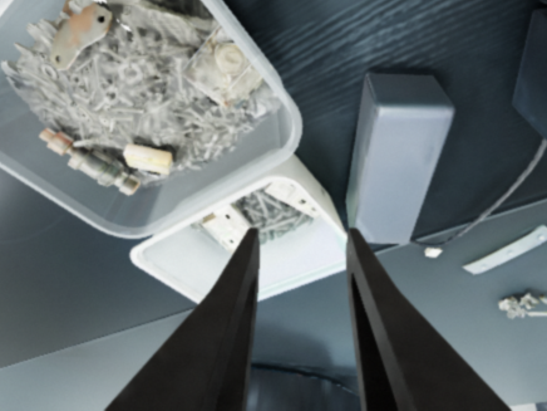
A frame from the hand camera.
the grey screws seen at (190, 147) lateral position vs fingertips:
8.4 cm to the left
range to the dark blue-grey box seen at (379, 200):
24.6 cm
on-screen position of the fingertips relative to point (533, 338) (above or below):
above
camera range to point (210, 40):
20.6 cm
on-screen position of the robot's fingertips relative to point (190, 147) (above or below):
below
